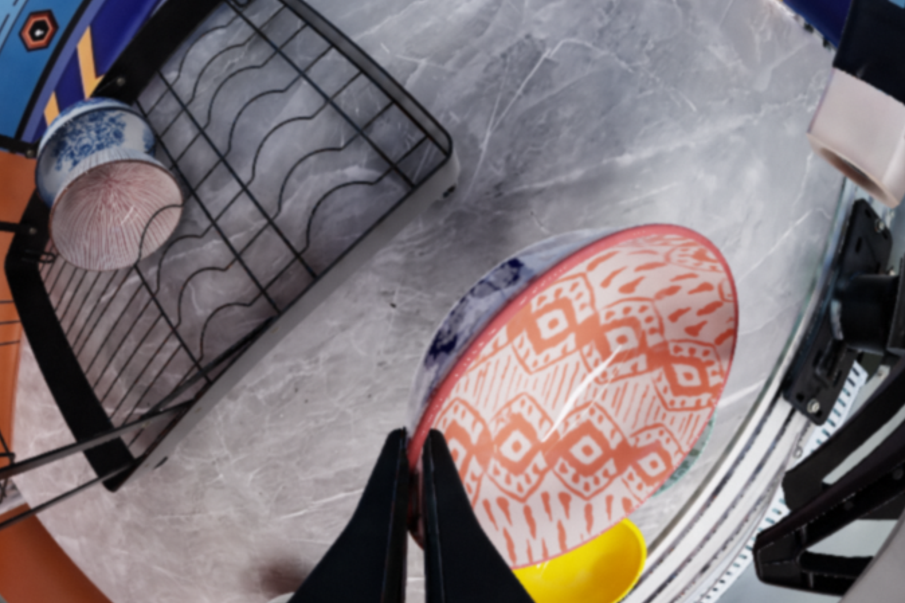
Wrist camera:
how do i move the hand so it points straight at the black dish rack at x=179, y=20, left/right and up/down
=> Left 213 mm and up 138 mm
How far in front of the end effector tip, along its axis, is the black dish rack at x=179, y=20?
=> 291 mm
